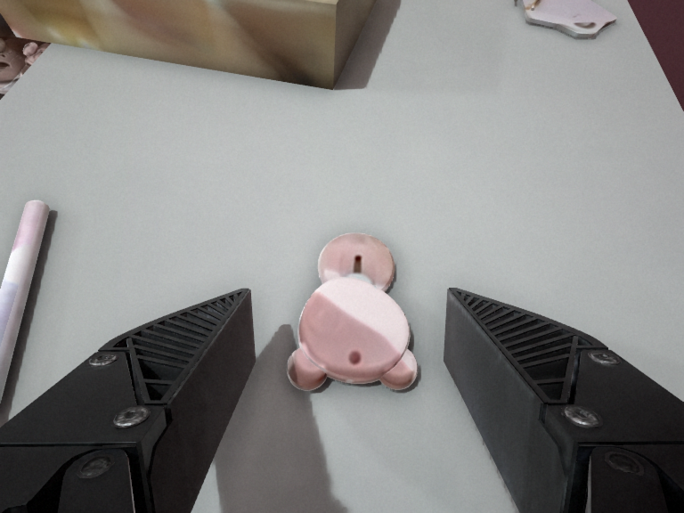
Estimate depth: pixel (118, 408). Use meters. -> Looks like 0.067 m.
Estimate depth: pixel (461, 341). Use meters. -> Looks like 0.114 m.
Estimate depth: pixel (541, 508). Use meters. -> Looks like 0.068 m.
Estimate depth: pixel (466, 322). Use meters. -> Looks like 0.109 m.
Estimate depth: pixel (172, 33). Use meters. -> Looks like 0.226 m.
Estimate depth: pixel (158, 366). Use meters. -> Looks like 0.083 m.
